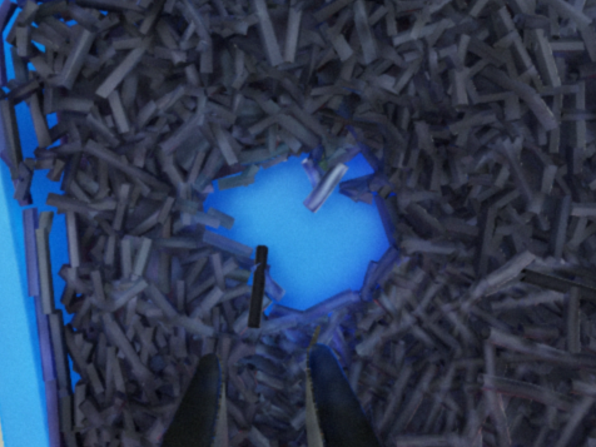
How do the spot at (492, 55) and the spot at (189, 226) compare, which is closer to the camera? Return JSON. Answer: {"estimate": "spot at (492, 55)"}
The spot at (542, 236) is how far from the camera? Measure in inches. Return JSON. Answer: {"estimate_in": 4.5}
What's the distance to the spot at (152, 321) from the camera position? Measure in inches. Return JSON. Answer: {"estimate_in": 4.4}
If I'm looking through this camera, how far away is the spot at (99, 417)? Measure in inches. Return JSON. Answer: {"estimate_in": 4.2}
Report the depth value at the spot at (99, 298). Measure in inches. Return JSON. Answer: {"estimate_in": 4.3}
